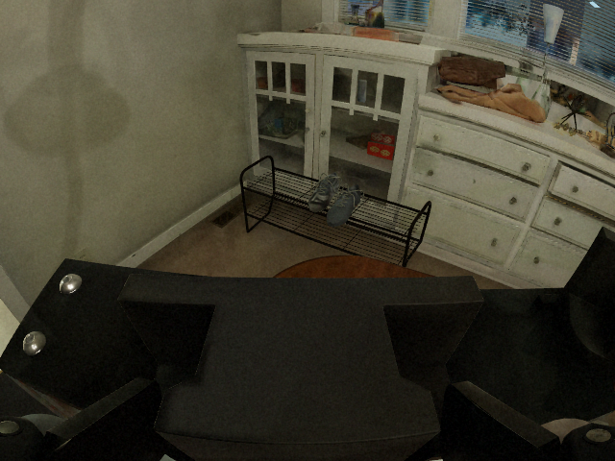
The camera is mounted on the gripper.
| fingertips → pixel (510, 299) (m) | 0.118 |
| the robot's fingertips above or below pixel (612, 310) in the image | below |
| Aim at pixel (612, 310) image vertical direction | up |
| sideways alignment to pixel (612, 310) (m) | 0.158 to the right |
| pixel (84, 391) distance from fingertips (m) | 0.088 |
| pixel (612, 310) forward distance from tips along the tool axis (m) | 0.028 |
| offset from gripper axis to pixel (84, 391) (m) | 0.085 to the left / 0.011 down |
